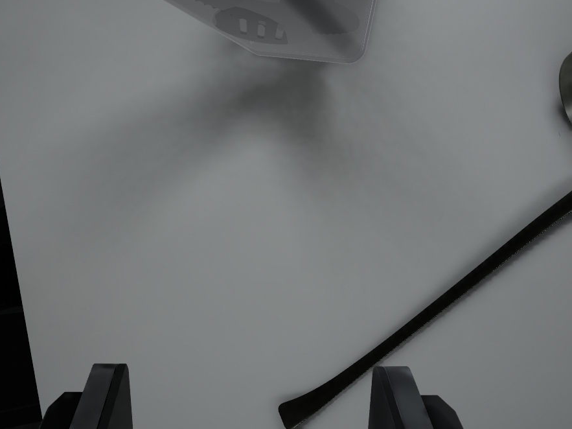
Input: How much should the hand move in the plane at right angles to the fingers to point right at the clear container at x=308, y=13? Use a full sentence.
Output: The sideways and vertical offset from the gripper's axis to the clear container at x=308, y=13 is 37 mm to the right and 60 mm up.
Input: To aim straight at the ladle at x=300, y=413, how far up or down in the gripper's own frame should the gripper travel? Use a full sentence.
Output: In the end effector frame, the vertical misalignment between the approach axis and the ladle at x=300, y=413 is 212 mm down.
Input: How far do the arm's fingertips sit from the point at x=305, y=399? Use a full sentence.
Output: The straight-line distance between the gripper tips and the point at x=305, y=399 is 334 mm.
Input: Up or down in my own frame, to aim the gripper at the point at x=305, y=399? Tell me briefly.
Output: Move down.
